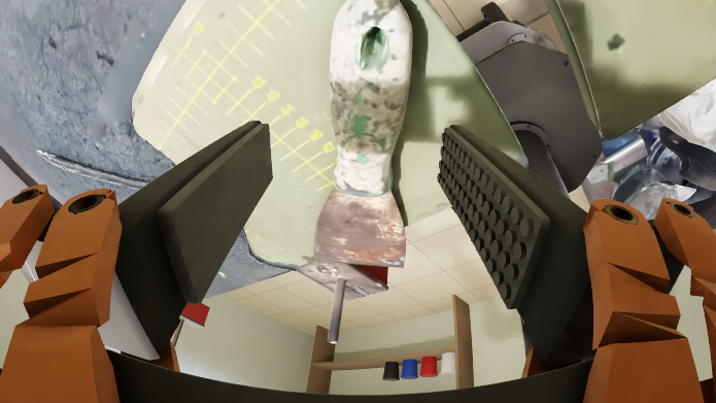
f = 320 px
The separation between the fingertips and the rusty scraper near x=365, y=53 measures 3.5 centimeters.
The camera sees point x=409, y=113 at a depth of 14.6 centimeters.
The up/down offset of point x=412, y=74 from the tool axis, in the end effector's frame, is 2.4 centimeters up.
